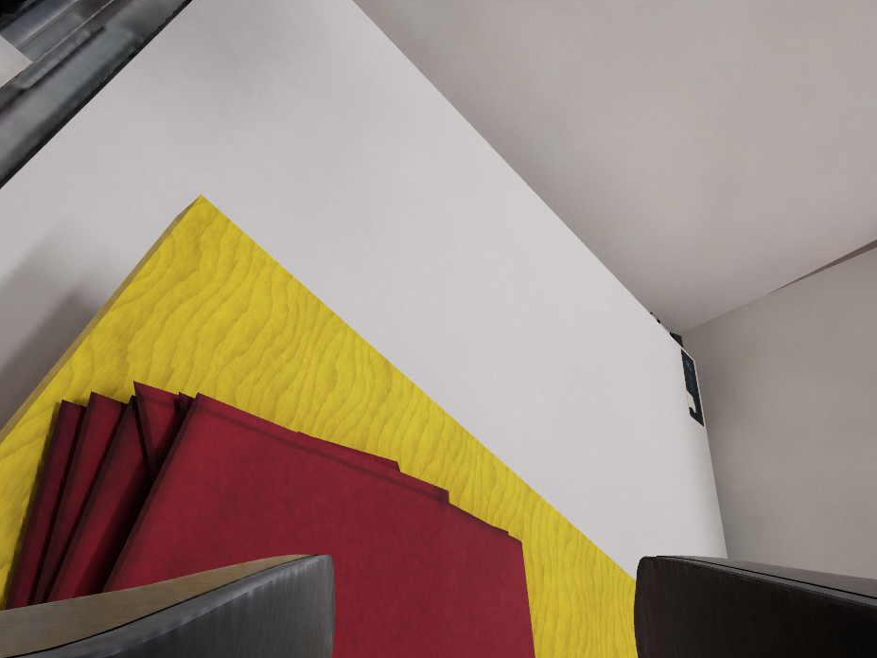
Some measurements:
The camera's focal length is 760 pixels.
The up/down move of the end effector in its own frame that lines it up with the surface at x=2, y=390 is 12 cm down.
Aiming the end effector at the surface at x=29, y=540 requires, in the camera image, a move down.
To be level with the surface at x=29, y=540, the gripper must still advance 9 cm.
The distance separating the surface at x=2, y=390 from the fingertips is 30 cm.
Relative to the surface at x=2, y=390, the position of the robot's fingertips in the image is lower.
